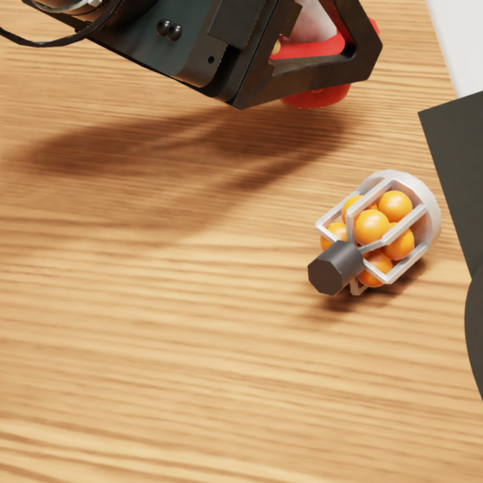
Q: I need the width of the bead basket. I need it in cm. No need to be exact. Don't use digits.
A: three centimetres
Q: Camera distance of the bead basket? I need it in cm. No need to be exact. Don't use digits.
A: forty-seven centimetres
